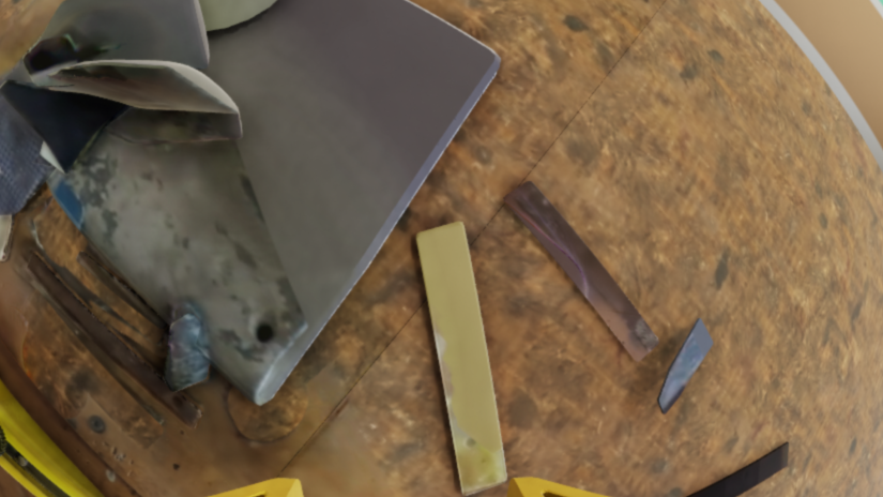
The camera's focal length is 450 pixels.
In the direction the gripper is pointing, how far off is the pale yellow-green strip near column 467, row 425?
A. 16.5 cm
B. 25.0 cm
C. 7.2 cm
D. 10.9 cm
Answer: C
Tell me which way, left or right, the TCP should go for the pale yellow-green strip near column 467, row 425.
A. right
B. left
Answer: A
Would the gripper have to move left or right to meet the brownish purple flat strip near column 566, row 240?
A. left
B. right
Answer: B
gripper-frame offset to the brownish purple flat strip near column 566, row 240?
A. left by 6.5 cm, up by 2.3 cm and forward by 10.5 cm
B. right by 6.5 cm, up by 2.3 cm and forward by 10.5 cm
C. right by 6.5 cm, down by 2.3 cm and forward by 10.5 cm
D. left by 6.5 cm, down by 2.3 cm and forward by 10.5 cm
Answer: B
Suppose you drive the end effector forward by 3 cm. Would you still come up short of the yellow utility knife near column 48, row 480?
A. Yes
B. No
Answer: A
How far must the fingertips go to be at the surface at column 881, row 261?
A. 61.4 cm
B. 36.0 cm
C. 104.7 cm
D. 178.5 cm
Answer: B
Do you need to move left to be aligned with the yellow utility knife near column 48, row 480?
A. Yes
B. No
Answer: A
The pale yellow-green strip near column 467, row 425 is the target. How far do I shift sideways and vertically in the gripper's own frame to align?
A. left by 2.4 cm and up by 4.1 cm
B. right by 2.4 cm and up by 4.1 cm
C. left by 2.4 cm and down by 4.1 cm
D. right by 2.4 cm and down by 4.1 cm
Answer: D
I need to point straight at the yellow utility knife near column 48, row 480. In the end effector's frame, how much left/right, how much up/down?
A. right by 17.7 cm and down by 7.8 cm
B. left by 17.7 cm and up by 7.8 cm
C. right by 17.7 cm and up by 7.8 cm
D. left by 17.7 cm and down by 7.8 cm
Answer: D
